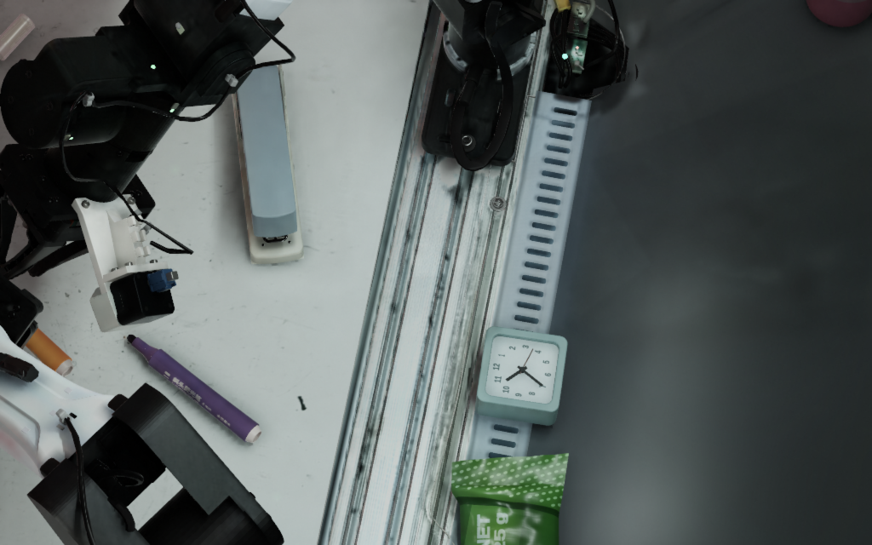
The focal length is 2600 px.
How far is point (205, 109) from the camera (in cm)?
198.6
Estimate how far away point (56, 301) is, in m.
1.920
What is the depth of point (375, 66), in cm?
200.5
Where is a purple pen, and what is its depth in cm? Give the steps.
Position in the image: (236, 423)
Opposite edges: (128, 334), (257, 438)
Apparent size = sqrt((257 - 128)^2 + (438 - 334)^2) = 166 px
True size ≈ 12.5 cm
Depth = focal length * true size / apparent size = 2600 * 12.5 / 166 = 195.8 cm
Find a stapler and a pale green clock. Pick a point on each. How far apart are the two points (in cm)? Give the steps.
Stapler: pixel (272, 203), depth ≈ 188.5 cm
Pale green clock: pixel (519, 383), depth ≈ 187.7 cm
Offset in the image plane ≈ 22.1 cm
Depth offset = 188.5 - 187.7 = 0.8 cm
Distance = sqrt(offset in the image plane^2 + depth offset^2) = sqrt(22.1^2 + 0.8^2) = 22.1 cm
